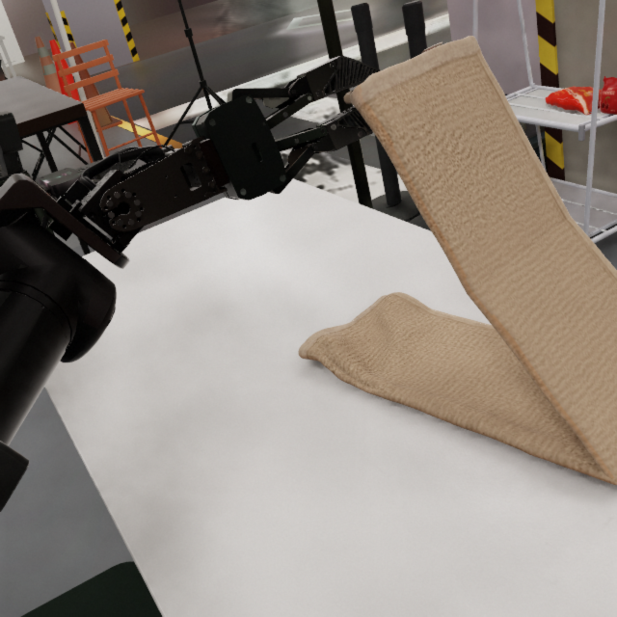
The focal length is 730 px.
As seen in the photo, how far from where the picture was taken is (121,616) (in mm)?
1206

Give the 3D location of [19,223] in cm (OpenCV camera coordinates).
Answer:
(-21.7, -6.4, 54.8)

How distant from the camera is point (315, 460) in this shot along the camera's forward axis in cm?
72.9

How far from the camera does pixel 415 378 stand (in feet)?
2.60

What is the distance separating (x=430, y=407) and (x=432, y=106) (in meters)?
0.29

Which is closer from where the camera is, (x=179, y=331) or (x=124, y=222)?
(x=124, y=222)

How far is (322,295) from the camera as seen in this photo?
1021 millimetres

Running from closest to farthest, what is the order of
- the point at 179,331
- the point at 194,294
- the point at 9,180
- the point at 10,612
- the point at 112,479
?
the point at 9,180
the point at 112,479
the point at 179,331
the point at 194,294
the point at 10,612

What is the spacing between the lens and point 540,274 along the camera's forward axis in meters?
0.65

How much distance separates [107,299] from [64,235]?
0.06m

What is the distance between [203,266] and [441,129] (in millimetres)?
639

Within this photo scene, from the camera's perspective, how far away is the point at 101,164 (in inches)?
23.38

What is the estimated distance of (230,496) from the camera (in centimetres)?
71.2

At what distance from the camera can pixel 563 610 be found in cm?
53.0

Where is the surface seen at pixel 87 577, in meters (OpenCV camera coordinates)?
(-0.529, 0.644, 1.744)

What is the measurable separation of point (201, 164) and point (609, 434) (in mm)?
399

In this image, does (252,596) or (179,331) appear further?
(179,331)
